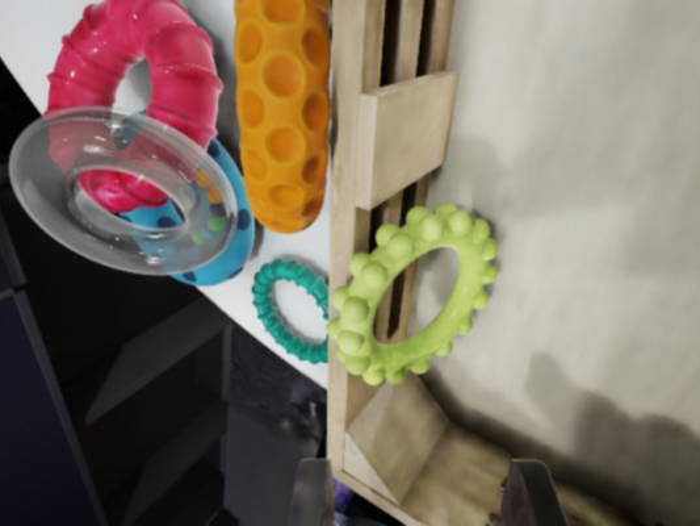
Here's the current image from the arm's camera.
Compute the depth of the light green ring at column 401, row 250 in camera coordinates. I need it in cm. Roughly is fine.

12

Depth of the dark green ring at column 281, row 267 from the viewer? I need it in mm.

228

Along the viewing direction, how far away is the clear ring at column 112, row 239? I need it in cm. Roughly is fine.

20

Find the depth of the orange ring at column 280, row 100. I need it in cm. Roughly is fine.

10

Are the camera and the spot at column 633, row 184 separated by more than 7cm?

Yes.

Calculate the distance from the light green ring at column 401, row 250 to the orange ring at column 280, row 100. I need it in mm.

51

